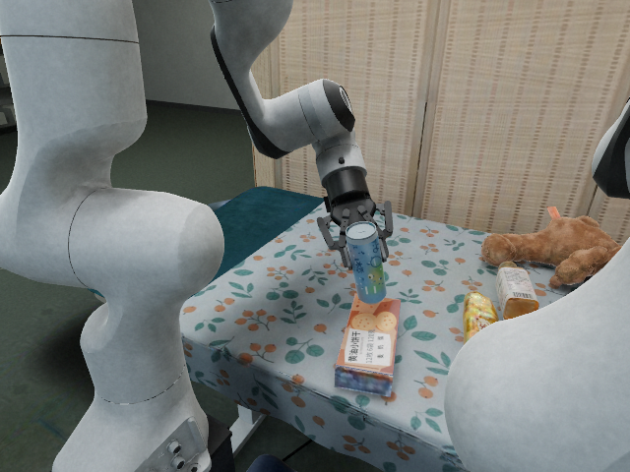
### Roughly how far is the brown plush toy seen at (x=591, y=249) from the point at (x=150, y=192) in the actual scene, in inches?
35.1

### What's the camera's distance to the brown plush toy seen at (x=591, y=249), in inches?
35.4

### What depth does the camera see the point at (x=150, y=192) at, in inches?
17.0

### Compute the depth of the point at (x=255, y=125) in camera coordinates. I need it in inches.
27.9

